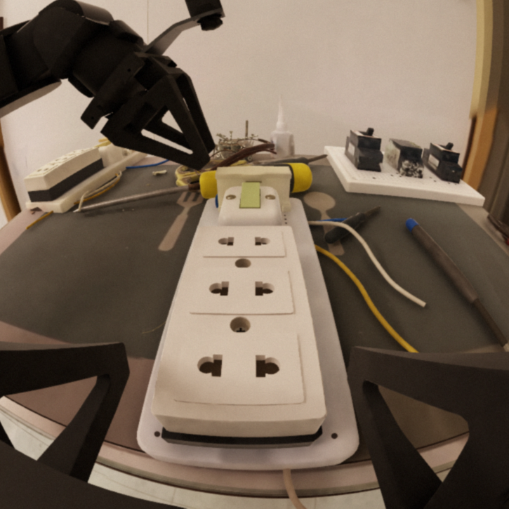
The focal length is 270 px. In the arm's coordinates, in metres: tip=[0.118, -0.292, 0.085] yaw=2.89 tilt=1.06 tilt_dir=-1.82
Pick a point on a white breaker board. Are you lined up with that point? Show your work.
White breaker board: pixel (422, 175)
Going straight down, the gripper lands at: (235, 374)
Error right in the picture ≈ 0.266 m
Error up in the picture ≈ 0.304 m
Picture right, in the arm's axes = (cos(yaw), sin(yaw)) = (cos(2.89), sin(2.89)) = (-0.969, 0.249)
Picture up, in the arm's axes = (-sin(yaw), cos(yaw)) = (-0.249, -0.969)
Move = error right × picture right + error up × picture up = 0.266 × (-0.969, 0.249) + 0.304 × (-0.249, -0.969) = (-0.333, -0.228) m
Goal = tip + move = (0.118, -0.292) + (-0.333, -0.228) = (-0.215, -0.520) m
Length of the move = √((-0.333)² + (-0.228)²) = 0.404 m
Lined up (within 0.02 m)? 0.404 ≥ 0.02, so no
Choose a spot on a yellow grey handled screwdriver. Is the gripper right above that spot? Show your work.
Yellow grey handled screwdriver: pixel (208, 192)
Going straight down, the gripper lands at: (235, 374)
Error right in the picture ≈ -0.045 m
Error up in the picture ≈ 0.218 m
Picture right, in the arm's axes = (cos(yaw), sin(yaw)) = (cos(2.89), sin(2.89)) = (-0.969, 0.249)
Picture up, in the arm's axes = (-sin(yaw), cos(yaw)) = (-0.249, -0.969)
Move = error right × picture right + error up × picture up = -0.045 × (-0.969, 0.249) + 0.218 × (-0.249, -0.969) = (-0.011, -0.222) m
Goal = tip + move = (0.118, -0.292) + (-0.011, -0.222) = (0.107, -0.514) m
Length of the move = √((-0.011)² + (-0.222)²) = 0.222 m
Lined up (within 0.02 m)? 0.222 ≥ 0.02, so no
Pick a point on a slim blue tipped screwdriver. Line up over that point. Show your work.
Slim blue tipped screwdriver: pixel (439, 253)
Going straight down, the gripper lands at: (235, 374)
Error right in the picture ≈ 0.167 m
Error up in the picture ≈ 0.110 m
Picture right, in the arm's axes = (cos(yaw), sin(yaw)) = (cos(2.89), sin(2.89)) = (-0.969, 0.249)
Picture up, in the arm's axes = (-sin(yaw), cos(yaw)) = (-0.249, -0.969)
Move = error right × picture right + error up × picture up = 0.167 × (-0.969, 0.249) + 0.110 × (-0.249, -0.969) = (-0.189, -0.065) m
Goal = tip + move = (0.118, -0.292) + (-0.189, -0.065) = (-0.071, -0.357) m
Length of the move = √((-0.189)² + (-0.065)²) = 0.200 m
Lined up before moving (within 0.02 m)? 0.200 ≥ 0.02, so no
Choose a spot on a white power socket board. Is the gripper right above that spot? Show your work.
White power socket board: pixel (104, 161)
Going straight down, the gripper lands at: (235, 374)
Error right in the picture ≈ -0.240 m
Error up in the picture ≈ 0.341 m
Picture right, in the arm's axes = (cos(yaw), sin(yaw)) = (cos(2.89), sin(2.89)) = (-0.969, 0.249)
Picture up, in the arm's axes = (-sin(yaw), cos(yaw)) = (-0.249, -0.969)
Move = error right × picture right + error up × picture up = -0.240 × (-0.969, 0.249) + 0.341 × (-0.249, -0.969) = (0.148, -0.390) m
Goal = tip + move = (0.118, -0.292) + (0.148, -0.390) = (0.266, -0.682) m
Length of the move = √(0.148² + (-0.390)²) = 0.417 m
Lined up (within 0.02 m)? 0.417 ≥ 0.02, so no
